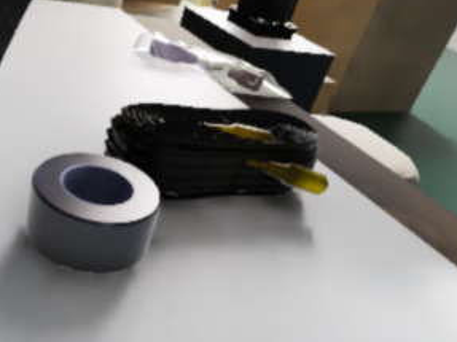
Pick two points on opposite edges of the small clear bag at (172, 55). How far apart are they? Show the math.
Physical size: about 6.7 cm
Edges: (137, 38), (212, 76)
Size in pixels = sqrt((212 - 137)^2 + (76 - 38)^2) = 84 px
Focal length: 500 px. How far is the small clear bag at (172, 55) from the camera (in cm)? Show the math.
Distance = focal length * physical size / size in pixels = 500 * 6.7 / 84 = 39.9 cm
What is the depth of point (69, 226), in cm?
16.9
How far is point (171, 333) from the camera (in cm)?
16.7
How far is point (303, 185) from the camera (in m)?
0.247
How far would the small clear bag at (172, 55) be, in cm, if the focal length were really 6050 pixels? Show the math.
Distance = focal length * physical size / size in pixels = 6050 * 6.7 / 84 = 482.6 cm
